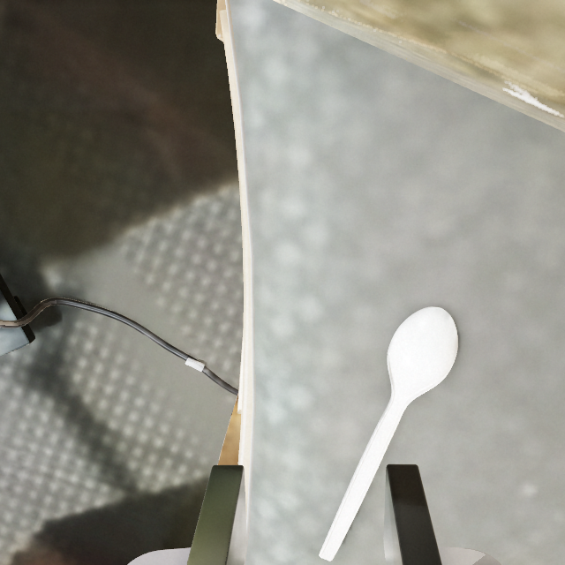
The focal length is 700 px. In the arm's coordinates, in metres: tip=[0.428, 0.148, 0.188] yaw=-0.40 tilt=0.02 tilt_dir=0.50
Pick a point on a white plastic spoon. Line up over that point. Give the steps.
White plastic spoon: at (411, 357)
Where the gripper would land: (308, 263)
Gap right in the image ~ 0.055 m
Gap up in the image ~ -0.047 m
Image right, in the arm's axes = (cos(yaw), sin(yaw)) = (cos(-0.40), sin(-0.40)) = (0.921, -0.389)
Image up, in the arm's axes = (-sin(yaw), cos(yaw)) = (0.389, 0.921)
Move = gap right * image right + gap up * image up = 0.055 * (0.921, -0.389) + (-0.047) * (0.389, 0.921) = (0.032, -0.065) m
New position = tip + move = (0.428, 0.148) + (0.032, -0.065) = (0.460, 0.083) m
Length of the move = sqrt(0.032**2 + (-0.065)**2) = 0.072 m
Lined up before the move (within 0.02 m)? 0.072 >= 0.02, so no
